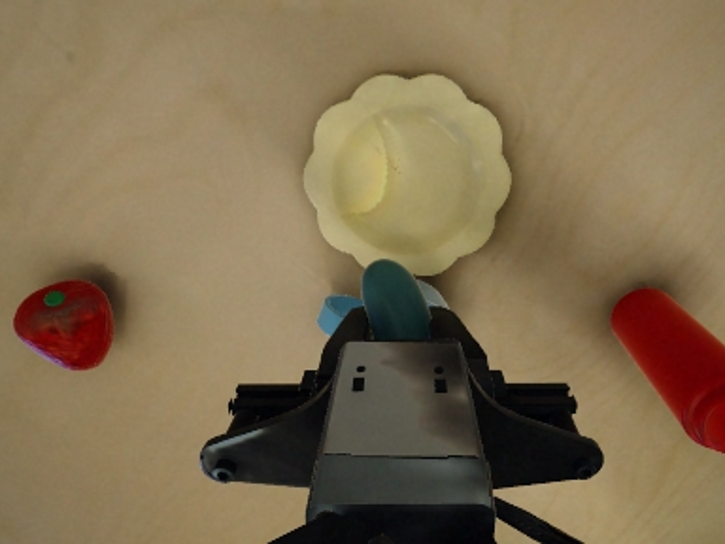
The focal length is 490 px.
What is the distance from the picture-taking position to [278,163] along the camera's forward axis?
0.240m

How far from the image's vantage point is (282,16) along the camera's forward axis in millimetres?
216

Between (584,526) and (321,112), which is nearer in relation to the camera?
(321,112)

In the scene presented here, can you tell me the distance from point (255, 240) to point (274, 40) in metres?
0.095

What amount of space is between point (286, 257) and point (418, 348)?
161 millimetres

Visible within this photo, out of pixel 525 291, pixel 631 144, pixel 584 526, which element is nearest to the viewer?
pixel 631 144

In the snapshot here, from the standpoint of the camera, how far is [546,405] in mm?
134

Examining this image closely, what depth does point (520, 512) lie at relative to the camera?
0.305ft

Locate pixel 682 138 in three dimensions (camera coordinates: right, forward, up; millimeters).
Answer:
(151, 218, 63)

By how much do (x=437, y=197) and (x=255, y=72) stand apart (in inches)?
3.96

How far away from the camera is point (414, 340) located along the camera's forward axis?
11.1 centimetres

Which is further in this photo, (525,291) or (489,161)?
(525,291)

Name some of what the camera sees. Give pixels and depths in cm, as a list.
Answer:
- teal cucumber [395, 308]: 15.5 cm
- cream plate [412, 165]: 23.2 cm
- red strawberry [76, 339]: 24.5 cm

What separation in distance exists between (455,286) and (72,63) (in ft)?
0.681

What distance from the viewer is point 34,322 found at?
0.240 metres

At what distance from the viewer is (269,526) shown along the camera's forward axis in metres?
0.332

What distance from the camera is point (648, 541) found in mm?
312

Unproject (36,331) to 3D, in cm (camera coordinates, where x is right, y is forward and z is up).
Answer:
(-15.0, 24.0, -2.8)
